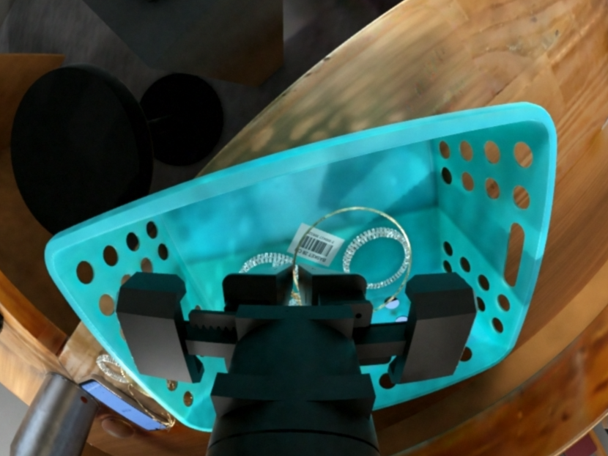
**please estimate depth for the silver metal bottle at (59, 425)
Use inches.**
Close to 11.1 inches.

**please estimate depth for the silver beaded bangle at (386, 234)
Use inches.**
Close to 9.4 inches.

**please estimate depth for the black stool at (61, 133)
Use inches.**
Close to 15.0 inches.

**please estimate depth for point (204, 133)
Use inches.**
Close to 42.0 inches.

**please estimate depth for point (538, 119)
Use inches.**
Close to 3.9 inches.

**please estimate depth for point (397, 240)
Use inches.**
Close to 10.1 inches.

